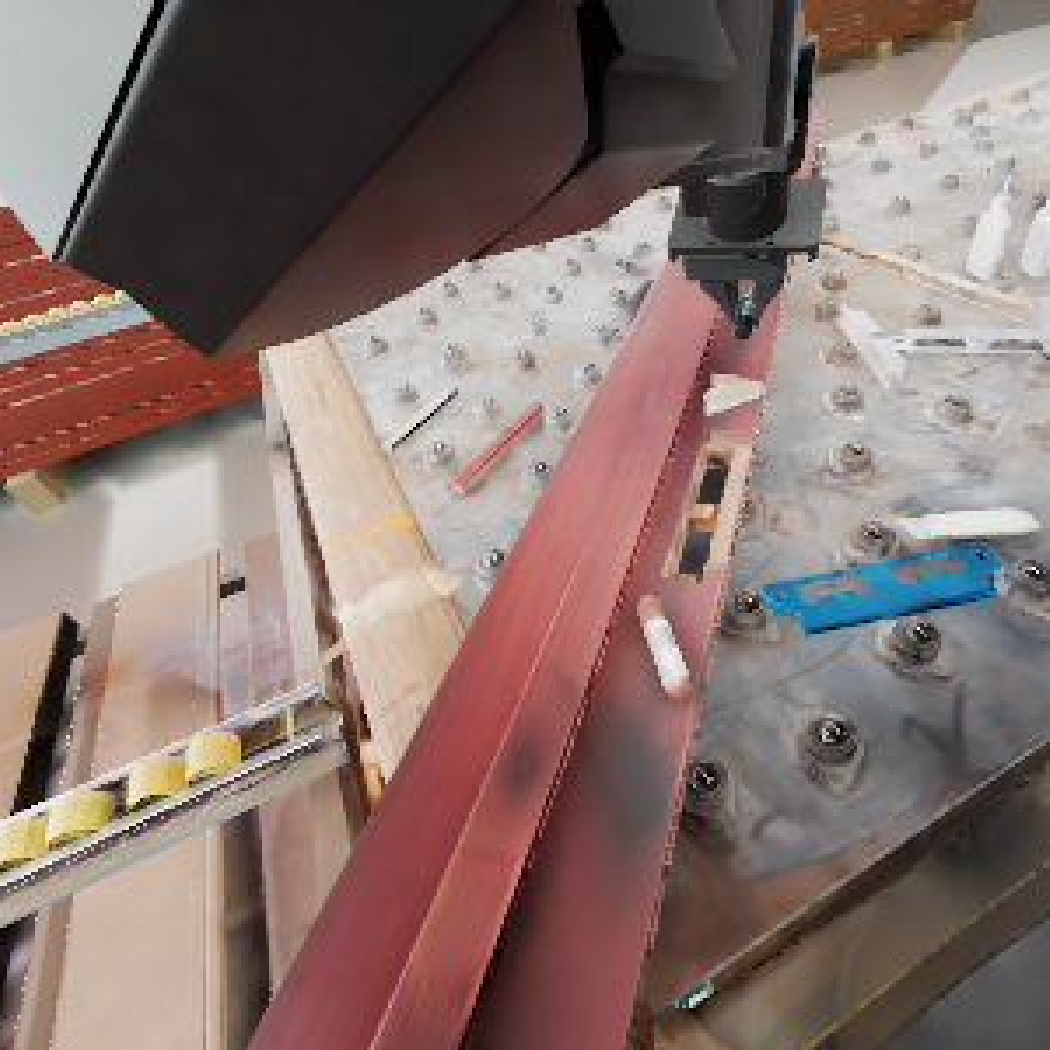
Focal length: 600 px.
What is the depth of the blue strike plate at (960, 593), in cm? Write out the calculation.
True size ≈ 14.2 cm
Edge pixels: (772, 612), (1003, 566)
Size in the image = √((1003 − 772)² + (612 − 566)²) = 236 px
Distance from the camera = focal length × true size ÷ size in the image = 600 × 14.2 ÷ 236 = 36.1 cm
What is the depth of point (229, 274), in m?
0.116
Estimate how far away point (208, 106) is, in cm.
8.6
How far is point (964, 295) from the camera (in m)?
0.592
